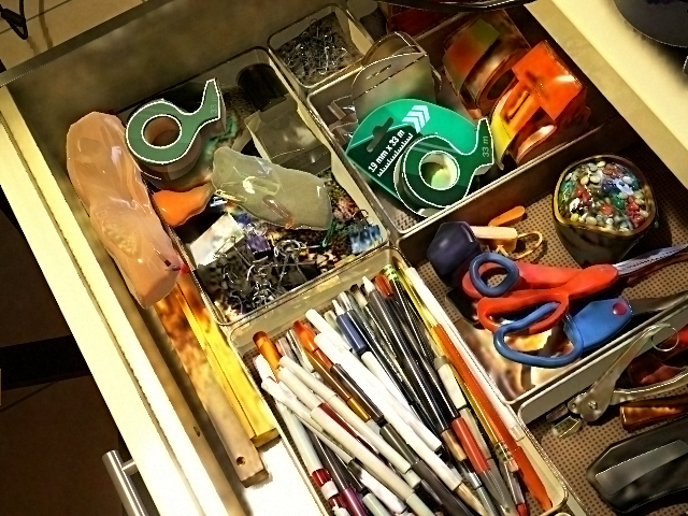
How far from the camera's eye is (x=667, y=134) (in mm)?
592

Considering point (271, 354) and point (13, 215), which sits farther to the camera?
point (13, 215)

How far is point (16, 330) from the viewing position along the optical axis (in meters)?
1.599

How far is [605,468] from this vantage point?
666 millimetres

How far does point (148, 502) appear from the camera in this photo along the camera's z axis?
4.392 feet

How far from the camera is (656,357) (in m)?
0.715

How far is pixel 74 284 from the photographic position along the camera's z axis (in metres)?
0.628

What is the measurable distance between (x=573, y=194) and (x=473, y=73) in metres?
0.136

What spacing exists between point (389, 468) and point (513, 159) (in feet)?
0.928

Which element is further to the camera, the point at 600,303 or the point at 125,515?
the point at 125,515

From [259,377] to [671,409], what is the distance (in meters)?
0.304

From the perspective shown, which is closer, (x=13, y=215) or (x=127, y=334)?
(x=127, y=334)

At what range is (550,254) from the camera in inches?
30.44

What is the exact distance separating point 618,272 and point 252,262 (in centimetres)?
28.3

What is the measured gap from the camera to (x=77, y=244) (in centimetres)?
66.5

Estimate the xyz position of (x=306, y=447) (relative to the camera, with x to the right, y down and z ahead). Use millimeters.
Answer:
(-26, 135, 697)

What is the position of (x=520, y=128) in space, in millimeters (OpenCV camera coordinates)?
(136, -100, 755)

